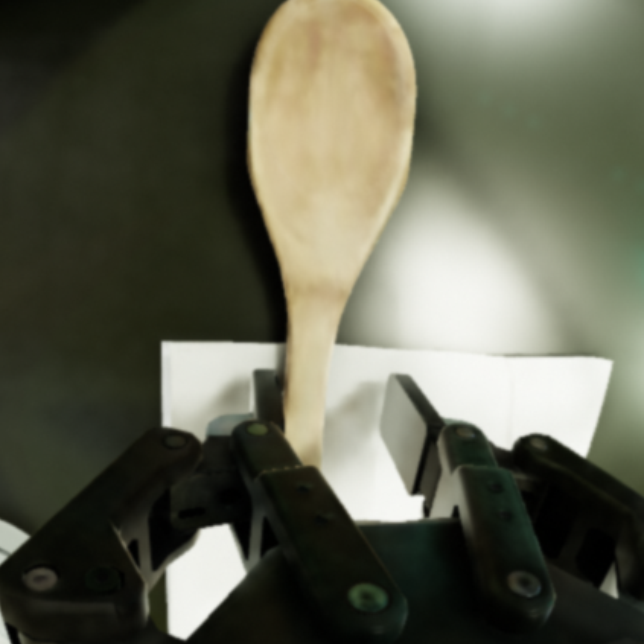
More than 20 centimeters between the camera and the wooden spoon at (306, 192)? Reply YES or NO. NO
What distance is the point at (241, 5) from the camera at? 14.2 centimeters
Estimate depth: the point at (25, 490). 17.6 centimeters
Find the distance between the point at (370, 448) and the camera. 18.9 centimeters
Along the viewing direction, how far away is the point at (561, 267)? 18.3 centimeters
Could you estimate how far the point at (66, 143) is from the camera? 14.5 centimeters
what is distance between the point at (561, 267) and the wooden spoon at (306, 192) 9.6 centimeters
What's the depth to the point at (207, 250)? 16.2 centimeters
